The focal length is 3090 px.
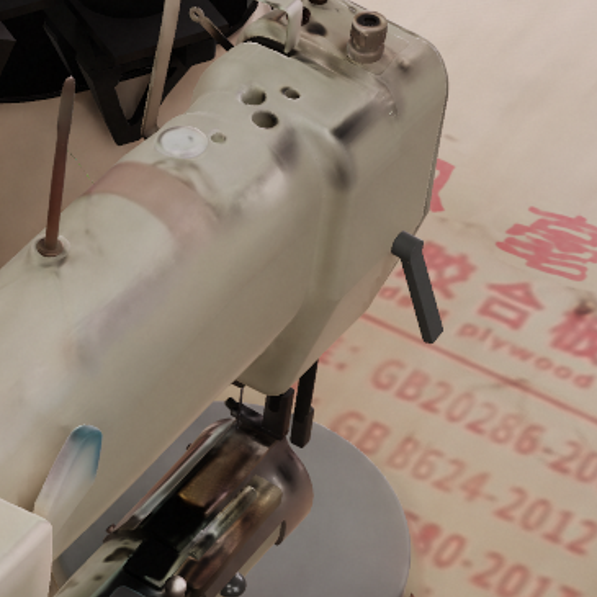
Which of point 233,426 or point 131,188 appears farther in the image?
point 233,426

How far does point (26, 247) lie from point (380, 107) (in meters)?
0.172

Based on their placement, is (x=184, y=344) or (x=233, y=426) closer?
(x=184, y=344)

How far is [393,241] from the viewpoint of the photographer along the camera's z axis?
136.5cm

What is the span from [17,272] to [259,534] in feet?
0.968

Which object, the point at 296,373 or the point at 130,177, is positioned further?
the point at 296,373

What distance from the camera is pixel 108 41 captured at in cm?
155.7

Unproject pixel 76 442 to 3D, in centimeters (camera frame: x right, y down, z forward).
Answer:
(-8.3, 5.4, 115.6)

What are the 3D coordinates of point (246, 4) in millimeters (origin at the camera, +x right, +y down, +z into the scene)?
(-29, -165, 1725)

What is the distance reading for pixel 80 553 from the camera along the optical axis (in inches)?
62.45

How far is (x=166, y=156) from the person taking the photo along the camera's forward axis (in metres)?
1.262

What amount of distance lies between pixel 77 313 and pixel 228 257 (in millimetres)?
82

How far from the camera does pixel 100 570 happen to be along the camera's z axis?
56.05 inches

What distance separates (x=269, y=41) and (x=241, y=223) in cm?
10.3

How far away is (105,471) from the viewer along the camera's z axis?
1.224 meters

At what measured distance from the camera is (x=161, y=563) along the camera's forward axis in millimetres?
1421

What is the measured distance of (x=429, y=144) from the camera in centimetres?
134.9
